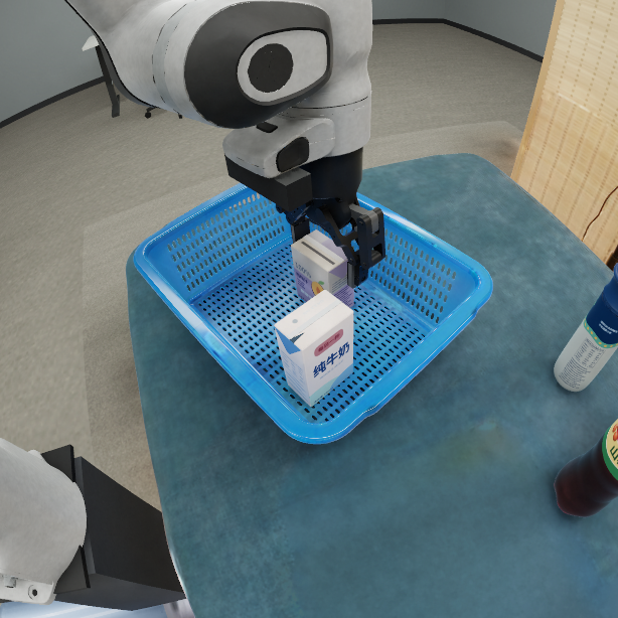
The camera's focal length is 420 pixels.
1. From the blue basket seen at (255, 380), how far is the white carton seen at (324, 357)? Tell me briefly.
~76 mm
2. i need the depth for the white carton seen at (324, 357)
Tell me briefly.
Around 395 mm.
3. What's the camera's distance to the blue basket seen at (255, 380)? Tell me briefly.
Roughly 351 mm.
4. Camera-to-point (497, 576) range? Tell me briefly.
I'd estimate 306 mm.
